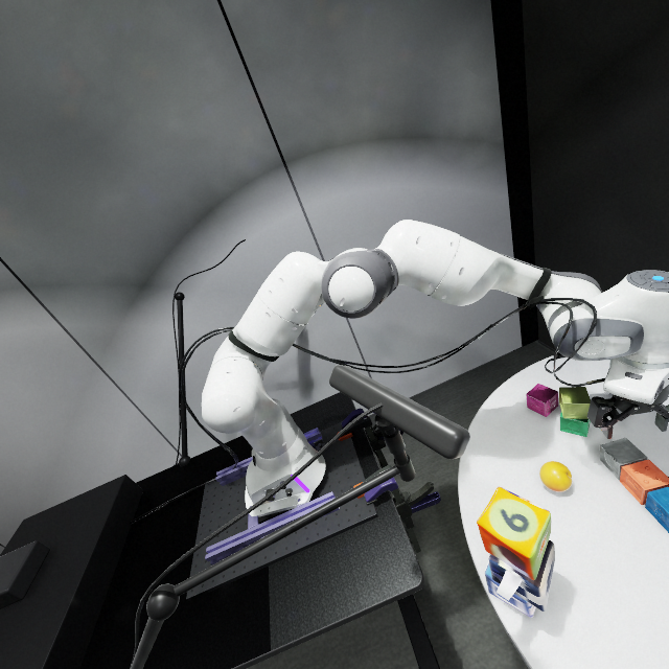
Ranking the gray block located at (628, 452) and the green block located at (578, 429) by depth, the farther comes out as the green block.
The depth at the orange red block located at (638, 473) is 652 mm.
In the depth comparison of the yellow sphere located at (559, 483) and the pink block located at (543, 396), the closer one is the yellow sphere.
